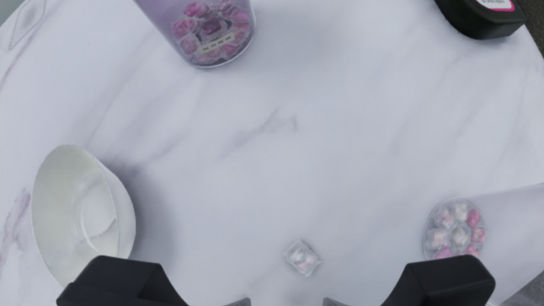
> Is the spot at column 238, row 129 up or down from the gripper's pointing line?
up
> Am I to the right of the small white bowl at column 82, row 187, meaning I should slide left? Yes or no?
yes
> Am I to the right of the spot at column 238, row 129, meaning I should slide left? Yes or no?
yes
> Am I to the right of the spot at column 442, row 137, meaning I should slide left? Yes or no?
no
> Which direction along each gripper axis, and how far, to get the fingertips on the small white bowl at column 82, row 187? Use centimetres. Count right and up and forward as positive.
(-20, +4, +7)
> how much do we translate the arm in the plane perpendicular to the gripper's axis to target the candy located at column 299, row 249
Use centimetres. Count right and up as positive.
(+1, +1)
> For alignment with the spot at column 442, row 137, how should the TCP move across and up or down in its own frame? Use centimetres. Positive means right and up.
(+13, +8)
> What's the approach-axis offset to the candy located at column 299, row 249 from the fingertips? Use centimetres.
4
